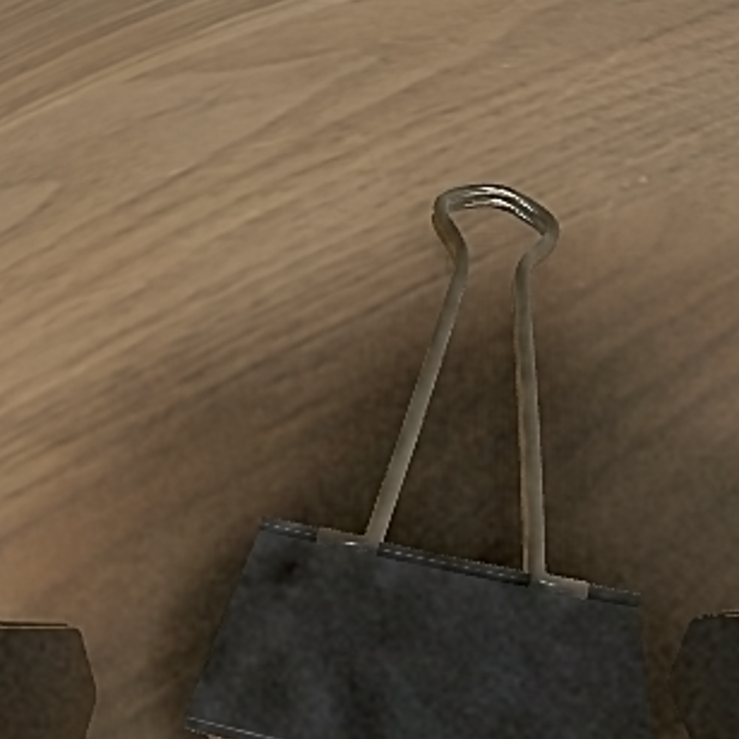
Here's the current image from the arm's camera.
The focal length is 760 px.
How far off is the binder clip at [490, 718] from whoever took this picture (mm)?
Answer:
approx. 73 millimetres
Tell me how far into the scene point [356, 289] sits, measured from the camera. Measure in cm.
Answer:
approx. 12.5 centimetres
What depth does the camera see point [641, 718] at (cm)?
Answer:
approx. 7.5 centimetres
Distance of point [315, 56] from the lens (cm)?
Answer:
approx. 15.3 centimetres
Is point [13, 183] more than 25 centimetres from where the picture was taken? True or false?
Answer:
false
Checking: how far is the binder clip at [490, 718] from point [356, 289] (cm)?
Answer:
approx. 7.4 centimetres
